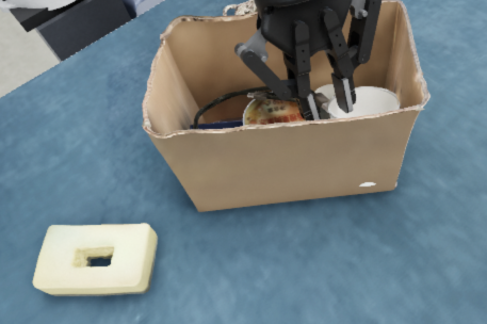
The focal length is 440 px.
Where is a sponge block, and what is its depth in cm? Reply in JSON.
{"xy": [85, 245], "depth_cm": 45.4}
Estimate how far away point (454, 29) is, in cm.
60.4
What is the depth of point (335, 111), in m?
0.462
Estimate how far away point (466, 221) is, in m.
0.467
